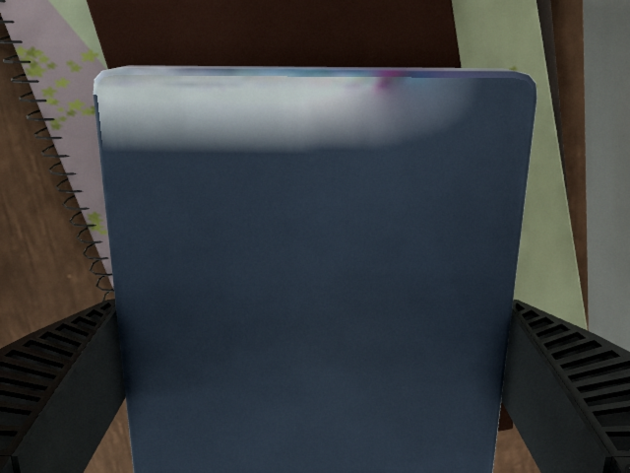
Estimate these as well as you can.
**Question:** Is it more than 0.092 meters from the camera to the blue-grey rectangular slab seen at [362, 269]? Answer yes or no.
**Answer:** yes

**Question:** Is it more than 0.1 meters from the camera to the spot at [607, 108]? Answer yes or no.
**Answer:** yes

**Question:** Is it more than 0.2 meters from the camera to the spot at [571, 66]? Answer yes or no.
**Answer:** yes

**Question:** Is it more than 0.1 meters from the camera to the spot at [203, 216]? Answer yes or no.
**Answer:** yes

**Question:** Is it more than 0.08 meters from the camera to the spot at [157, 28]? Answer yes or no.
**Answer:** yes

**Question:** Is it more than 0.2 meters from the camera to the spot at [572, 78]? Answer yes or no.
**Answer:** yes

